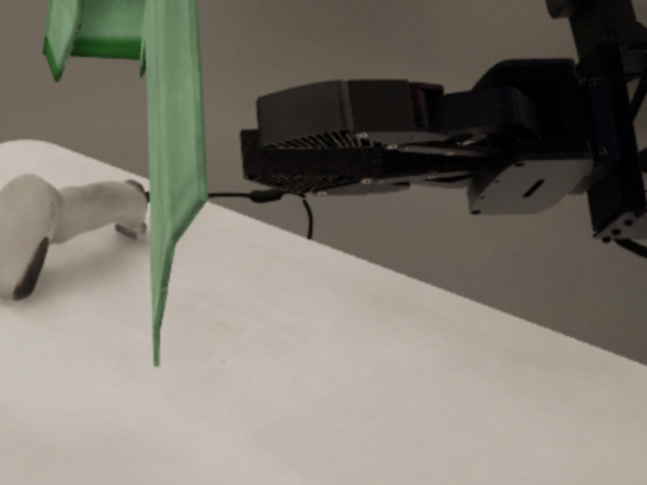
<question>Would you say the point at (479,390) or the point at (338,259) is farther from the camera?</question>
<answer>point at (338,259)</answer>
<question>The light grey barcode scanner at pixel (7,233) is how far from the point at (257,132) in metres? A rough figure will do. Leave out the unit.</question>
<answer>0.49</answer>
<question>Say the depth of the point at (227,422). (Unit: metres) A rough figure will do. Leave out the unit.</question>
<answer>1.08</answer>
